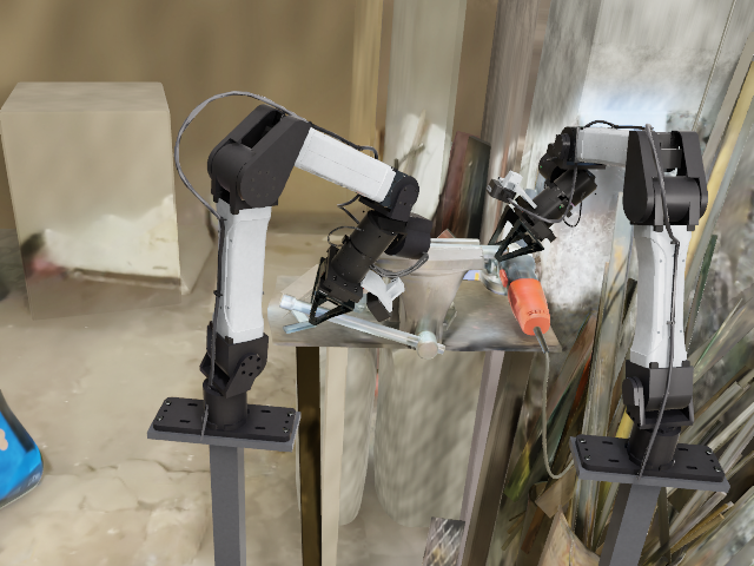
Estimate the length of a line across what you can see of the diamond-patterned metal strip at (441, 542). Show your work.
Real size ≈ 7.7 cm
Opposite edges: (426, 539), (460, 546)
Apparent size = sqrt((460 - 426)^2 + (546 - 539)^2) = 35 px
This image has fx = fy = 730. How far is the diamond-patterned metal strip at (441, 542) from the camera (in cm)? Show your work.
Distance from the camera = focal length * real size / apparent size = 730 * 7.7 / 35 = 160.6 cm
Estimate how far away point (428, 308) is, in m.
1.238
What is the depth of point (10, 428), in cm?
213.5
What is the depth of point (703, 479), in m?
1.024
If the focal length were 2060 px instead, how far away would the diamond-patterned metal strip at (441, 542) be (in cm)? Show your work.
Distance from the camera = focal length * real size / apparent size = 2060 * 7.7 / 35 = 453.2 cm
